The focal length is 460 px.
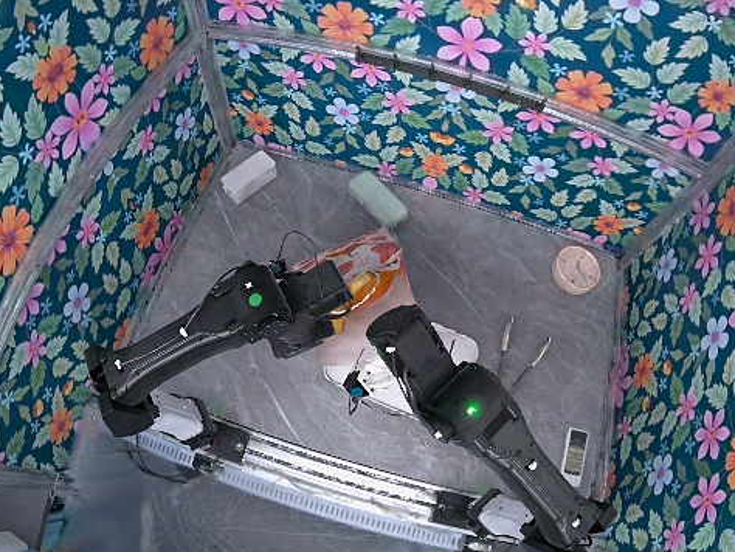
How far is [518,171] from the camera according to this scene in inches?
42.23

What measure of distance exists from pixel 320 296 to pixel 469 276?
1.997 ft

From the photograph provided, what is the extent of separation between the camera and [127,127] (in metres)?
0.800

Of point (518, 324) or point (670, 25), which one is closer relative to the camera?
point (670, 25)

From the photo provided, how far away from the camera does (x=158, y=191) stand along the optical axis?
1054mm

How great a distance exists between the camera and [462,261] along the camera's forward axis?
1.115m

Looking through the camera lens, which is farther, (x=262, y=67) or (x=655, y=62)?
(x=262, y=67)

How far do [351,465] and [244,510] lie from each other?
0.815 feet

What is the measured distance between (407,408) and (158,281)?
0.697 meters

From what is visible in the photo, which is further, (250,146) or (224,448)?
(250,146)

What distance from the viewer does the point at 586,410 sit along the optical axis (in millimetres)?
957

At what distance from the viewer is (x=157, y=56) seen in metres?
0.850

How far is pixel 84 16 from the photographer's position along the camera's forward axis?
0.606 meters

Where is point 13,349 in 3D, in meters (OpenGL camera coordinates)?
(-0.658, -0.119, -0.666)

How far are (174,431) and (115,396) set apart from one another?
0.266m

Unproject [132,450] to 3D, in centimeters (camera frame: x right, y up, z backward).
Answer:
(-53.4, -37.5, -88.3)

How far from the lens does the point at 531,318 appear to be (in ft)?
3.461

